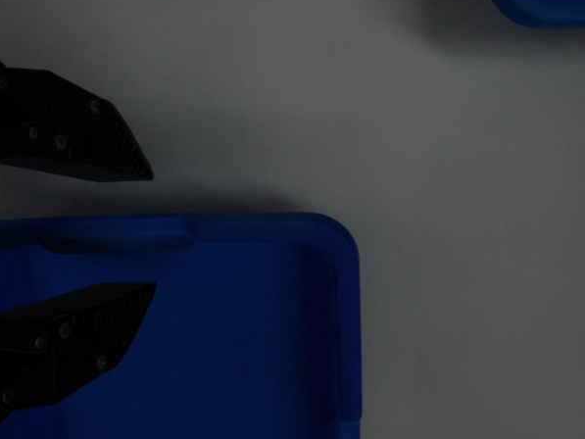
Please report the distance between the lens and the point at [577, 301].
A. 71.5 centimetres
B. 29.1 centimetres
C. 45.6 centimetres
B. 29.1 centimetres
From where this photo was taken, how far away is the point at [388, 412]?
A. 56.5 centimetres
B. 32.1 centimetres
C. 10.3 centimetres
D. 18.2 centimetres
B. 32.1 centimetres
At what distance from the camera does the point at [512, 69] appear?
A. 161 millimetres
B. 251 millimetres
B. 251 millimetres
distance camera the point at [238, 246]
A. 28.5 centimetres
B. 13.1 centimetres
A. 28.5 centimetres
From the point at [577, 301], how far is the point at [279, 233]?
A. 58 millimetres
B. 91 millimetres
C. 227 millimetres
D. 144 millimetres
C. 227 millimetres
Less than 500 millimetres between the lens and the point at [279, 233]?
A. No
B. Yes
B. Yes
